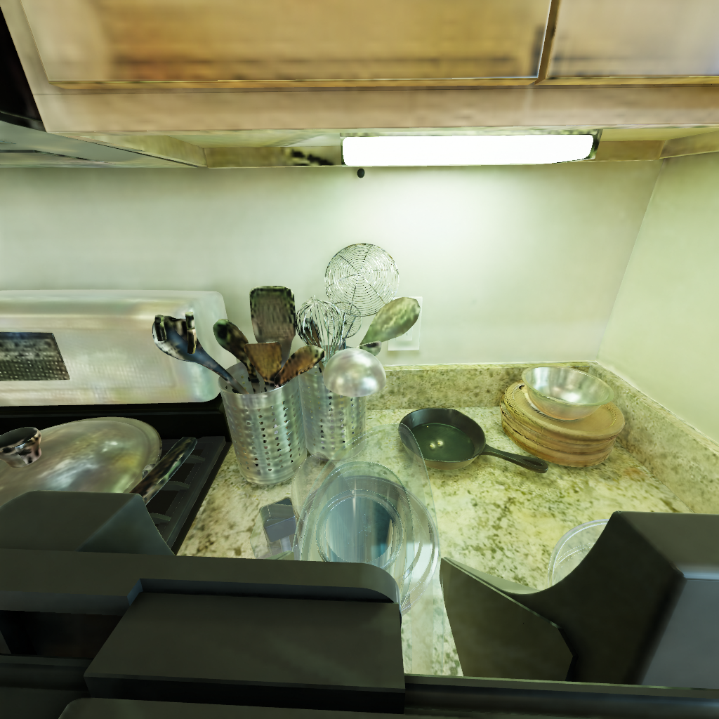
Operator: which one is more distant the silver ladle seen at [345, 372] or the brown plate seen at [541, 449]
Tell me briefly.
Robot: That's the brown plate.
Operator: Can you tell if the serving spoon seen at [397, 317] is more than 200 millimeters away from the camera? Write 1 for yes and 0 for no.
Robot: 1
Operator: Depth-wise, which is further back, the bowl seen at [576, 392] or the spot at [76, 470]? Tell me briefly.
Robot: The bowl seen at [576, 392], by depth.
Operator: Estimate how far from the lens the small black skillet seen at [457, 449] is. Tell me briefly.
Robot: Looks like 606 millimeters.
